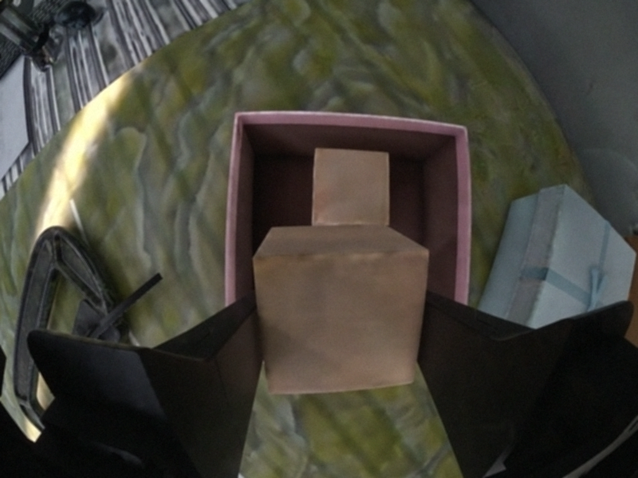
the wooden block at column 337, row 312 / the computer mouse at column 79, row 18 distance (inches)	18
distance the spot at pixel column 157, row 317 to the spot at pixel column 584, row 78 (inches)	19
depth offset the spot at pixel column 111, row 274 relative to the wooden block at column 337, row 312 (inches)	6
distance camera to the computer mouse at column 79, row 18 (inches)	8
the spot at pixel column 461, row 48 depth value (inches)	10
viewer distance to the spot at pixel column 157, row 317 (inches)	9
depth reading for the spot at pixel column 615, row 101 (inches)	6
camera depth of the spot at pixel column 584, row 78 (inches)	7
